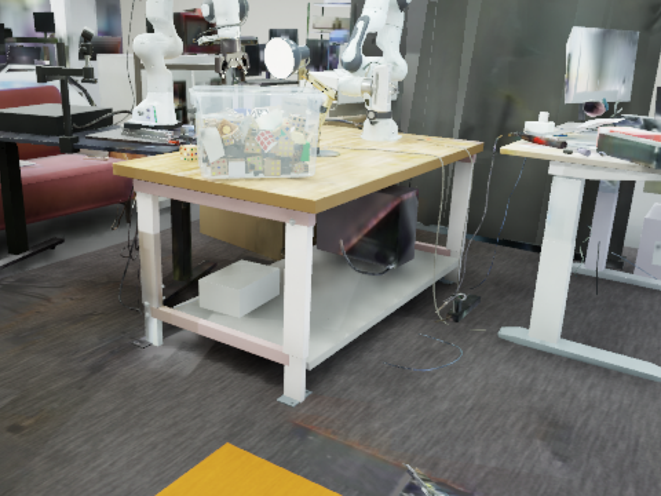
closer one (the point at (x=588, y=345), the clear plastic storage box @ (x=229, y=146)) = The clear plastic storage box @ (x=229, y=146)
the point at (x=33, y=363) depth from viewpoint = 2.4 m
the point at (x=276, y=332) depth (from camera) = 2.4 m
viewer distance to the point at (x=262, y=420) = 2.1 m
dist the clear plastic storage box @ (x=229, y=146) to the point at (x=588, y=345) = 1.7 m
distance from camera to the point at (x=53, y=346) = 2.5 m
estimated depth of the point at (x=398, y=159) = 2.7 m
